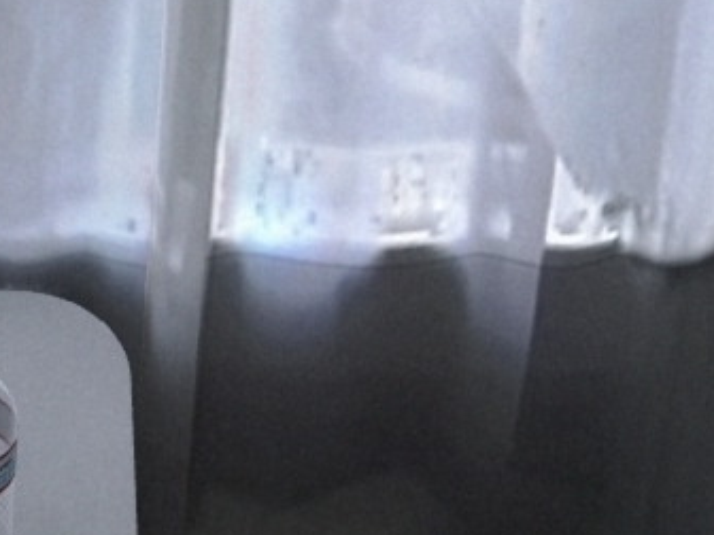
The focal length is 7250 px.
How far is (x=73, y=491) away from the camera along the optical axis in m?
4.94

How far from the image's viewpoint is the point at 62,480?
4943mm

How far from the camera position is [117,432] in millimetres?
4975

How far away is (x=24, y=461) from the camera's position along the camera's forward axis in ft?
16.25
